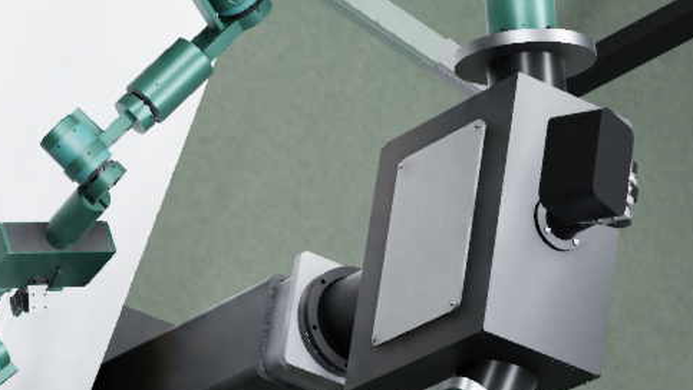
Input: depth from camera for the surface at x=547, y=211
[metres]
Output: 4.05 m
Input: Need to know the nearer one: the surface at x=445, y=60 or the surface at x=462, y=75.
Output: The surface at x=462, y=75
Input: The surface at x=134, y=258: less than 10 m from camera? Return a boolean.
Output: True
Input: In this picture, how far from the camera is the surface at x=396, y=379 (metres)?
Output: 4.12 m
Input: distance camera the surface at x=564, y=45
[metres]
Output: 4.17 m
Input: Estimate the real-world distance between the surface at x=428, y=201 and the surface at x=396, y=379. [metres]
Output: 0.21 m
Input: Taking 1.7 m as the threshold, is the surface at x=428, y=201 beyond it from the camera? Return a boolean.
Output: True
